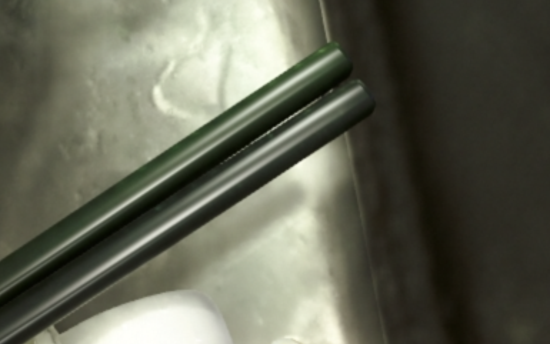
Determine whether the chopstick at 113,259 is positioned at a distance of less than 25 centimetres from the camera.
A. Yes B. No
Answer: A
Which would the camera see as farther away: the surface at 519,200 or the surface at 485,284?
A. the surface at 519,200 B. the surface at 485,284
Answer: B
camera to the surface at 19,273 longer than camera to the surface at 402,99?
A. Yes B. No
Answer: B
